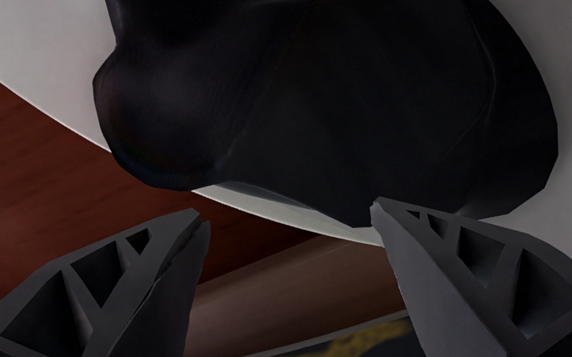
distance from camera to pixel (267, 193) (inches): 9.6
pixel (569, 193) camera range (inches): 9.5
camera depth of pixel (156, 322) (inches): 3.3
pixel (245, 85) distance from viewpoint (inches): 7.6
